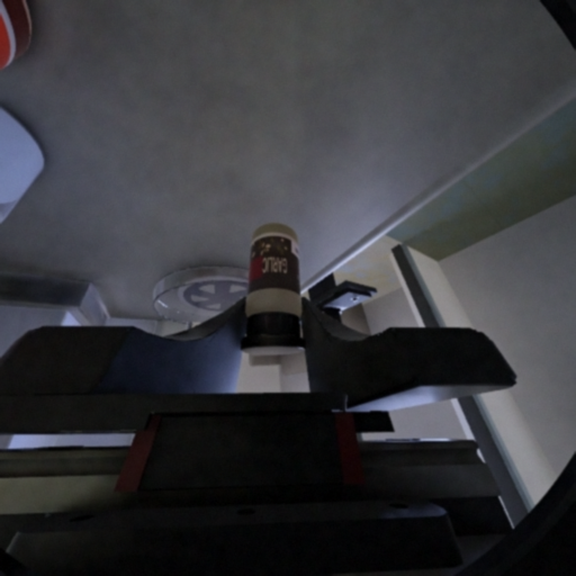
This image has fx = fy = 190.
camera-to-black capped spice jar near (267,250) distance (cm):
13.8
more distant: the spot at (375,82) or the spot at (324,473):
spot at (375,82)
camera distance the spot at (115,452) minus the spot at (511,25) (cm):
-7.5
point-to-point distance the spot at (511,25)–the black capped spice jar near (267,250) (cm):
18.4
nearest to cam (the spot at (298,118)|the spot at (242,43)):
spot at (242,43)
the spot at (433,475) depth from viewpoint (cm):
2.9
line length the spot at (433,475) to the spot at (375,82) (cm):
18.4
